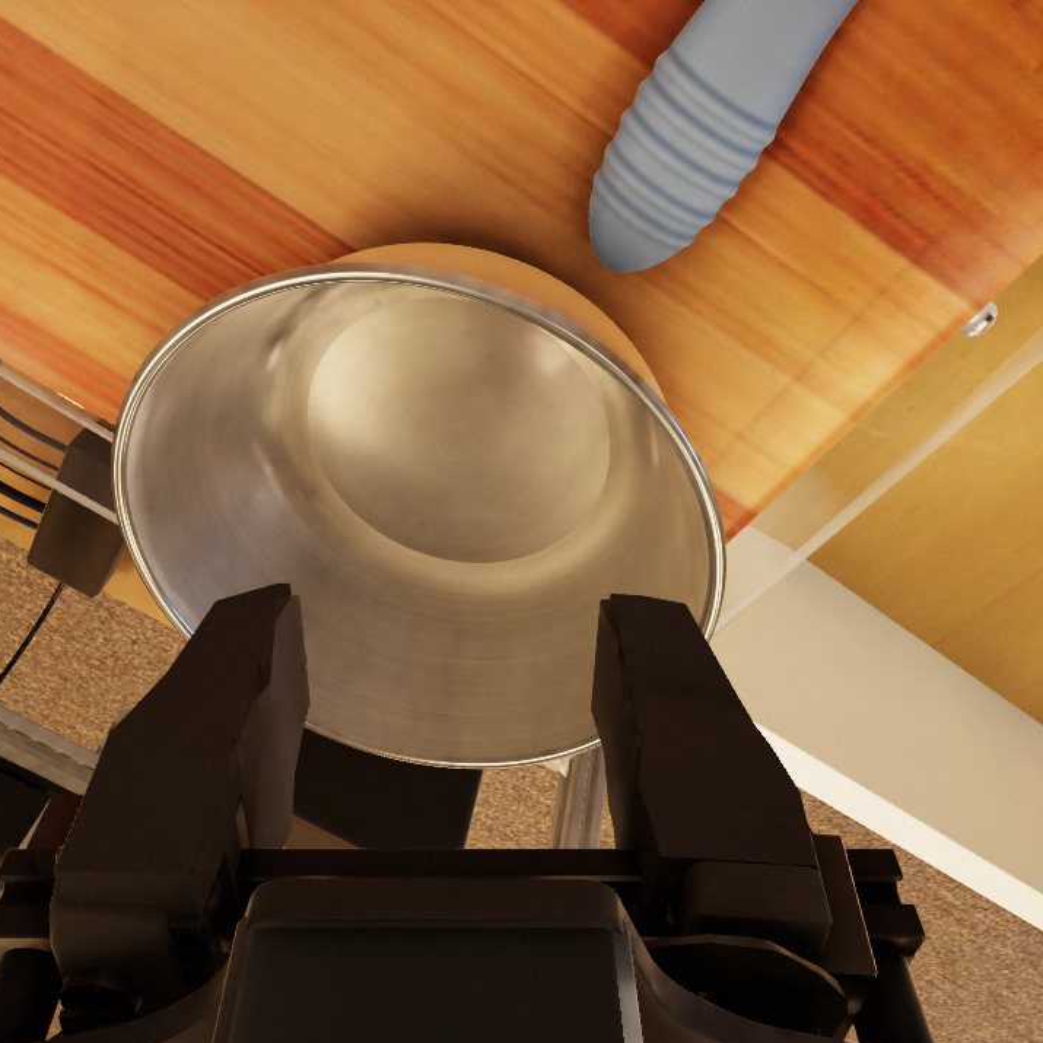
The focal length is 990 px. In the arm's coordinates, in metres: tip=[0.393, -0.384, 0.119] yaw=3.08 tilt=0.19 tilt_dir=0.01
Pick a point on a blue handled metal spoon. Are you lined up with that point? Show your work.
Blue handled metal spoon: pixel (671, 129)
Going straight down, the gripper lands at: (543, 368)
Gap right in the image ≈ 0.021 m
Gap up in the image ≈ 0.052 m
Image right, in the arm's axes = (cos(yaw), sin(yaw)) = (cos(3.08), sin(3.08)) = (-0.998, 0.062)
Image up, in the arm's axes = (-sin(yaw), cos(yaw)) = (-0.062, -0.998)
Move = gap right × image right + gap up × image up = 0.021 × (-0.998, 0.062) + 0.052 × (-0.062, -0.998) = (-0.024, -0.051) m
New position = tip + move = (0.393, -0.384) + (-0.024, -0.051) = (0.369, -0.435) m
Length of the move = √((-0.024)² + (-0.051)²) = 0.056 m
Lined up (within 0.02 m)? 0.056 ≥ 0.02, so no
